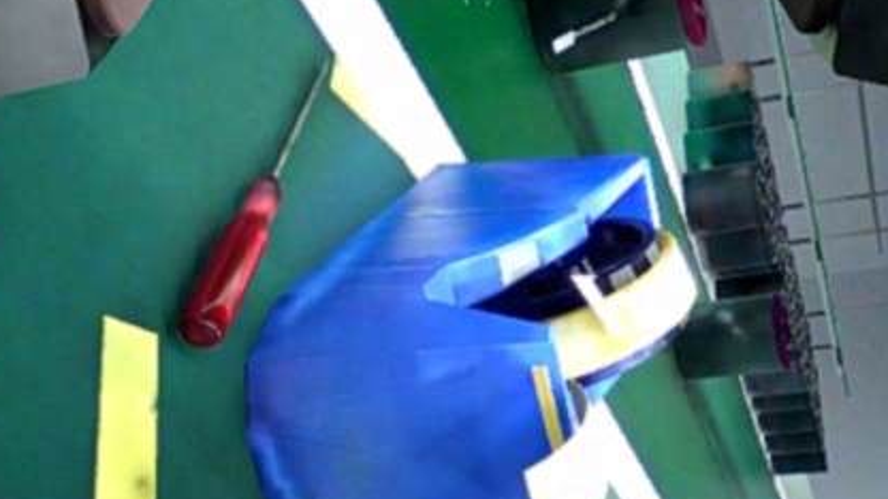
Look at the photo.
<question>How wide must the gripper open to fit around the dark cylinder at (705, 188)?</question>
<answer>To grasp the dark cylinder at (705, 188), the gripper must open about 89 millimetres.</answer>
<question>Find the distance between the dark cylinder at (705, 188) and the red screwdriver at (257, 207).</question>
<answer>The actual distance between the dark cylinder at (705, 188) and the red screwdriver at (257, 207) is close to 907 millimetres.</answer>
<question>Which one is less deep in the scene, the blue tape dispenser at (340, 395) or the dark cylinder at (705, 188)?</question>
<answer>Between the blue tape dispenser at (340, 395) and the dark cylinder at (705, 188), the one more in the foreground is the blue tape dispenser.</answer>
